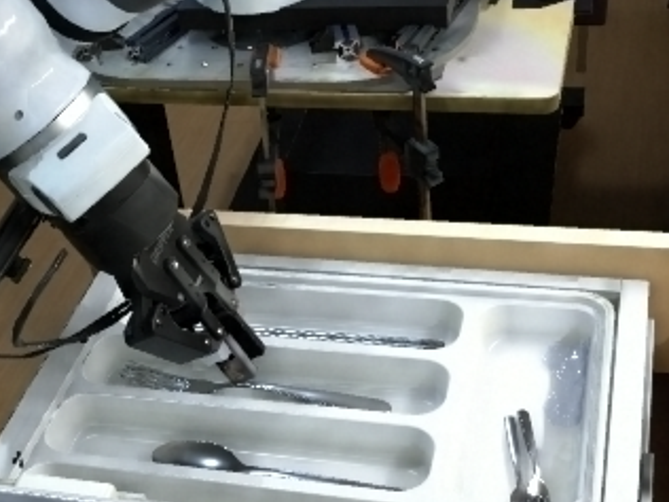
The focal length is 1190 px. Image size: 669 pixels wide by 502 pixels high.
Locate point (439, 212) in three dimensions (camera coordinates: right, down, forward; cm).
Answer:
(18.1, -6.6, 211.0)

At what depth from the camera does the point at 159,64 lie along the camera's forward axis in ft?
4.237

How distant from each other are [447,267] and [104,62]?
1.890ft

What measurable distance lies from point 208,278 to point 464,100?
488 millimetres

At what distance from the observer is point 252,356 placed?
0.843 metres

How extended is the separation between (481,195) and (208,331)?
4.362 ft

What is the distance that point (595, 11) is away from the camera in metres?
1.546

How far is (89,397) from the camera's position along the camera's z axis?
824 mm

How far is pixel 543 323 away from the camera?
2.843 ft

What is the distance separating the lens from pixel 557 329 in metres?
0.867

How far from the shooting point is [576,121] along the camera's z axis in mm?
2536

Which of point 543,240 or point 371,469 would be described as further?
point 543,240

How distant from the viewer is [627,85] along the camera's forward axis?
266.0 cm

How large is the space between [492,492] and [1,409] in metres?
1.386

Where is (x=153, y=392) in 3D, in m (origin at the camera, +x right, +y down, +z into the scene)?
(-0.126, 0.098, 0.817)
